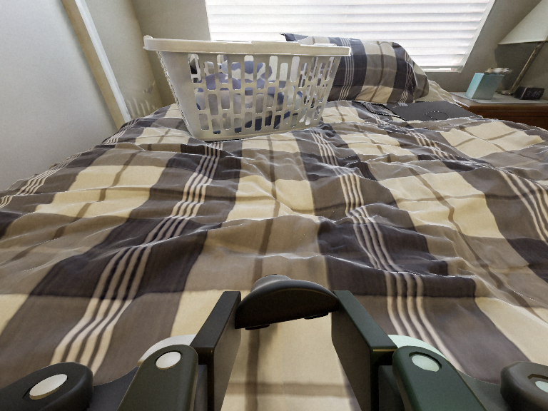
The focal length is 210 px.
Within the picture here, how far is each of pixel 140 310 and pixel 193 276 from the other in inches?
2.27

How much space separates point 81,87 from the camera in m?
1.026

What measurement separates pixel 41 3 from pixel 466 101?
2173 mm

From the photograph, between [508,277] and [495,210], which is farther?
[495,210]

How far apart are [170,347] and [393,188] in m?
0.460

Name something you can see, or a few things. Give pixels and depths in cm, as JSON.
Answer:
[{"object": "white laundry basket", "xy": [183, 86], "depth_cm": 54.0}, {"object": "tissue box", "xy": [487, 81], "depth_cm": 129.1}]

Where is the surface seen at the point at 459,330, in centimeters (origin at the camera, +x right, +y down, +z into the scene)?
(18.4, 12.5, 21.1)

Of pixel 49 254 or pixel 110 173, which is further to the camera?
pixel 110 173

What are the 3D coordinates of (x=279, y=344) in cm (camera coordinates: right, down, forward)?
(0.5, 13.2, 20.1)

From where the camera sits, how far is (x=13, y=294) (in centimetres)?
21.5

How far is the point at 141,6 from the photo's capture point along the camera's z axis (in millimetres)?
1321

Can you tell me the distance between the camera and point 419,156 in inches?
21.91

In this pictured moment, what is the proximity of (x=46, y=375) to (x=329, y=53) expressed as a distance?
73.7cm

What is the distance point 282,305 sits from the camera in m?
0.077

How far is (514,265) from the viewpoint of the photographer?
0.996 ft

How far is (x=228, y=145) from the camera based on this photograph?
0.614 m

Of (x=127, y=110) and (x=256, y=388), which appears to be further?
(x=127, y=110)

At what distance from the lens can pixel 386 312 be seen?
0.741ft
